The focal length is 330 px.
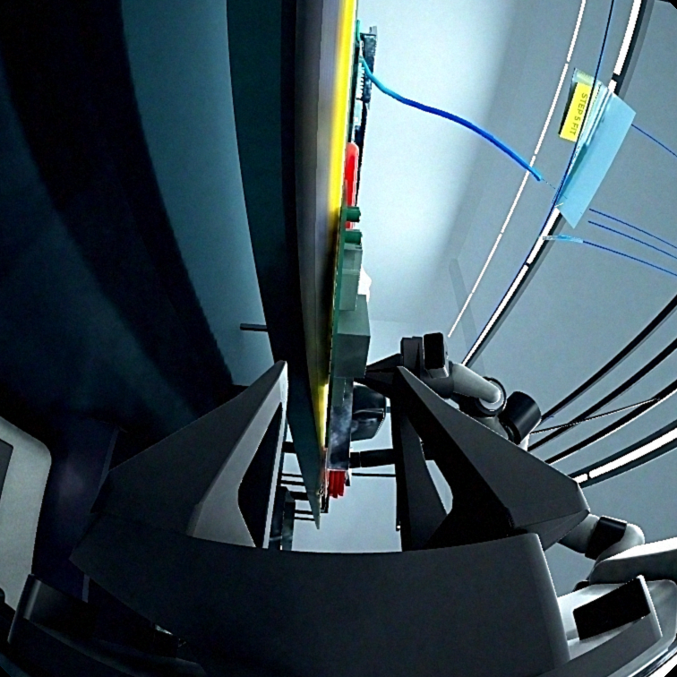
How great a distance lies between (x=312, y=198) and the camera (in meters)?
0.092

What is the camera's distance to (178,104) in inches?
40.26

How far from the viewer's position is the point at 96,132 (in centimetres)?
62.6

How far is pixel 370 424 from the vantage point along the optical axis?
94.4cm

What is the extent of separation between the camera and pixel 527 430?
15.11 inches

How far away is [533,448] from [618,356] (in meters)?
0.631

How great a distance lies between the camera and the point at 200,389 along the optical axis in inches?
68.50

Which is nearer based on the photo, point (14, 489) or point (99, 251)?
point (14, 489)

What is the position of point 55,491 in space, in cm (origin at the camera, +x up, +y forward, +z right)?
(-35.8, 49.3, -66.1)

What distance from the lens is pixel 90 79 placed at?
0.510 m

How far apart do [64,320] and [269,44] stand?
0.954m

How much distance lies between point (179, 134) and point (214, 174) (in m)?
0.478

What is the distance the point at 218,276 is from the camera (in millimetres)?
1900

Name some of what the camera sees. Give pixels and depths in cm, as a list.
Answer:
- grey-green rectangular block [349,359]: 12.6 cm

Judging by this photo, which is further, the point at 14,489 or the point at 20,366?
the point at 20,366

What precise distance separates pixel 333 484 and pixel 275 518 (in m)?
0.630

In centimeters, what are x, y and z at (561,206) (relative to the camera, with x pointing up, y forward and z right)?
(23.8, 45.7, 40.2)

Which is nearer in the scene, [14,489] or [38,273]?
[14,489]
